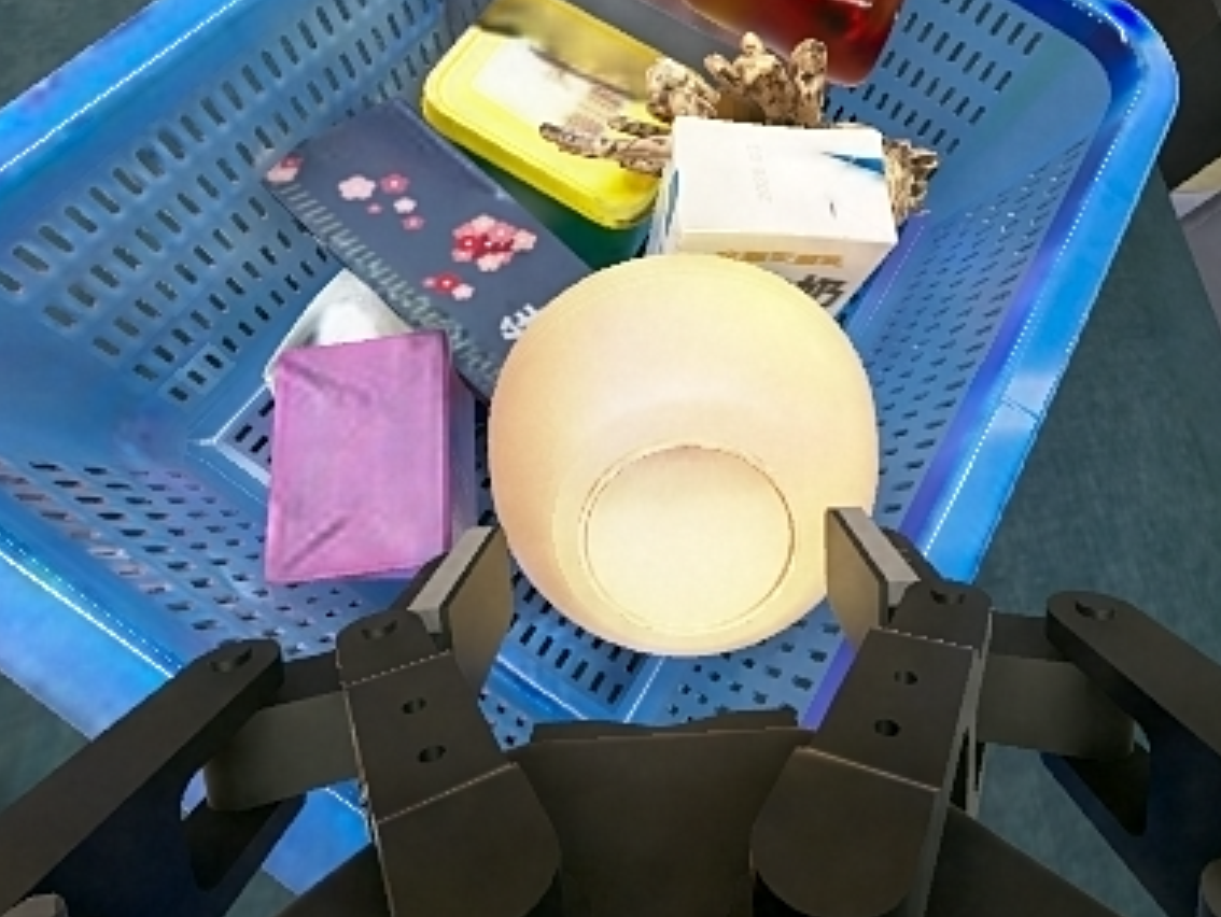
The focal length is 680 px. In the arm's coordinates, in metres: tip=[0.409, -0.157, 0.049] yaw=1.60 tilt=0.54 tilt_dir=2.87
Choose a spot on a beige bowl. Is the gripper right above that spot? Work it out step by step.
Beige bowl: pixel (644, 443)
Where the gripper would land: (659, 564)
Offset right in the image ≈ -0.005 m
Offset up in the image ≈ 0.025 m
Image right, in the arm's axes = (cos(yaw), sin(yaw)) = (cos(1.60), sin(1.60)) = (-0.029, 1.000)
Image up, in the arm's axes = (-sin(yaw), cos(yaw)) = (-1.000, -0.029)
Move = offset right * image right + offset up * image up = -0.005 * (-0.029, 1.000) + 0.025 * (-1.000, -0.029) = (-0.025, -0.006) m
Goal = tip + move = (0.409, -0.157) + (-0.025, -0.006) = (0.384, -0.163) m
Distance to move = sqrt((-0.025)^2 + (-0.006)^2) = 0.026 m
Lined up (within 0.02 m)? 0.026 >= 0.02, so no
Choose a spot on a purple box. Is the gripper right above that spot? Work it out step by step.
Purple box: pixel (363, 460)
Where the gripper would land: (659, 564)
Offset right in the image ≈ -0.078 m
Offset up in the image ≈ 0.034 m
Image right, in the arm's axes = (cos(yaw), sin(yaw)) = (cos(1.60), sin(1.60)) = (-0.029, 1.000)
Image up, in the arm's axes = (-sin(yaw), cos(yaw)) = (-1.000, -0.029)
Move = offset right * image right + offset up * image up = -0.078 * (-0.029, 1.000) + 0.034 * (-1.000, -0.029) = (-0.032, -0.079) m
Goal = tip + move = (0.409, -0.157) + (-0.032, -0.079) = (0.377, -0.236) m
Distance to move = sqrt((-0.032)^2 + (-0.079)^2) = 0.085 m
Lined up (within 0.02 m)? 0.085 >= 0.02, so no
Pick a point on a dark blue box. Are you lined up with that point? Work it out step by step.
Dark blue box: pixel (440, 230)
Where the gripper would land: (659, 564)
Offset right in the image ≈ -0.063 m
Offset up in the image ≈ 0.114 m
Image right, in the arm's axes = (cos(yaw), sin(yaw)) = (cos(1.60), sin(1.60)) = (-0.029, 1.000)
Image up, in the arm's axes = (-sin(yaw), cos(yaw)) = (-1.000, -0.029)
Move = offset right * image right + offset up * image up = -0.063 * (-0.029, 1.000) + 0.114 * (-1.000, -0.029) = (-0.112, -0.066) m
Goal = tip + move = (0.409, -0.157) + (-0.112, -0.066) = (0.297, -0.223) m
Distance to move = sqrt((-0.112)^2 + (-0.066)^2) = 0.130 m
Lined up (within 0.02 m)? 0.130 >= 0.02, so no
